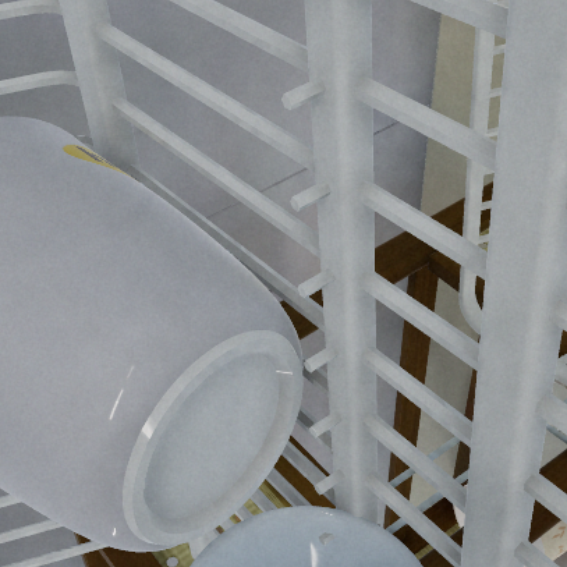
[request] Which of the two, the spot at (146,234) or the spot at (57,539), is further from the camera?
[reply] spot at (57,539)
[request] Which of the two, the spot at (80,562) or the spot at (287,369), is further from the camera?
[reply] spot at (80,562)
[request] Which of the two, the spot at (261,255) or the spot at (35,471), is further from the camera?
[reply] spot at (261,255)
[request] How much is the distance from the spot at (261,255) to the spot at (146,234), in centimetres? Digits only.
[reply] 47.7
